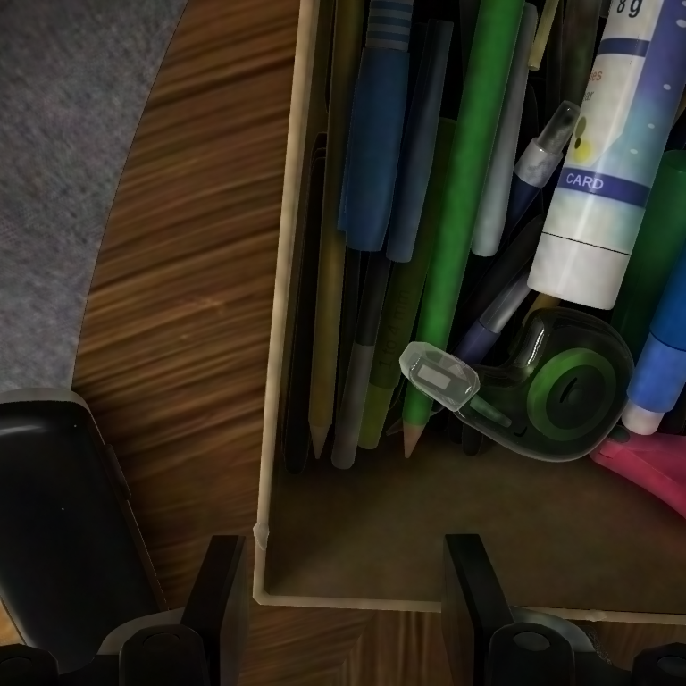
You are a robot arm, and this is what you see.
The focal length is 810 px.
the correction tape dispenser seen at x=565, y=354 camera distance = 0.246 m
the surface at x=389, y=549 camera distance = 0.240 m
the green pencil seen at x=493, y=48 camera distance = 0.197 m
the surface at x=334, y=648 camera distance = 0.383 m
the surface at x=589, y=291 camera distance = 0.206 m
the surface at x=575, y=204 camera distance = 0.205 m
